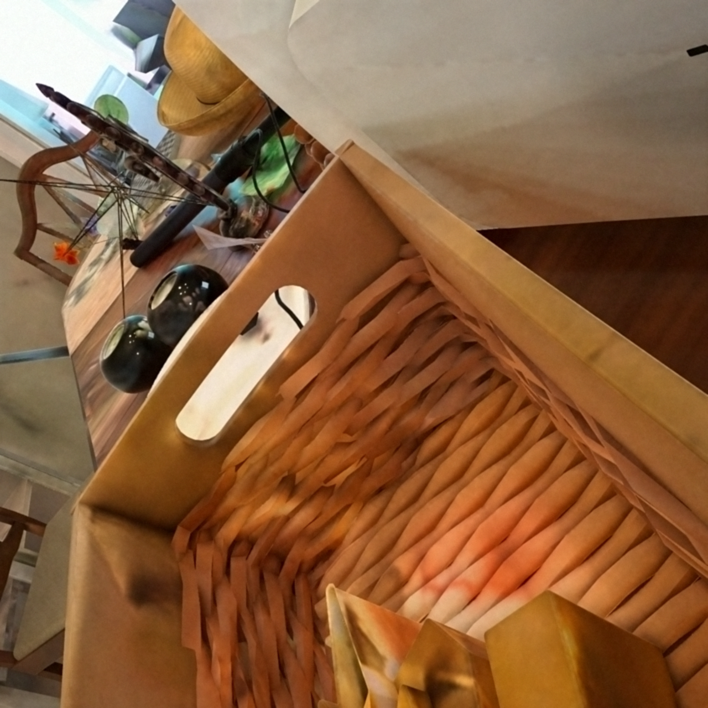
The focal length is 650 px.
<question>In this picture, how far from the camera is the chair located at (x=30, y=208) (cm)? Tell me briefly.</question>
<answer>Around 168.8 cm.</answer>
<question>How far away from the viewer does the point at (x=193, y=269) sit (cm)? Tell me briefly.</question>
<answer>It's about 56.7 cm away.</answer>
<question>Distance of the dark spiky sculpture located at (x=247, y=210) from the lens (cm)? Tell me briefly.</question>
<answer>I'd say 63.6 cm.</answer>
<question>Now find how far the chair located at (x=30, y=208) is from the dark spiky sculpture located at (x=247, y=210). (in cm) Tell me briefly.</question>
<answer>The distance is about 130.5 cm.</answer>
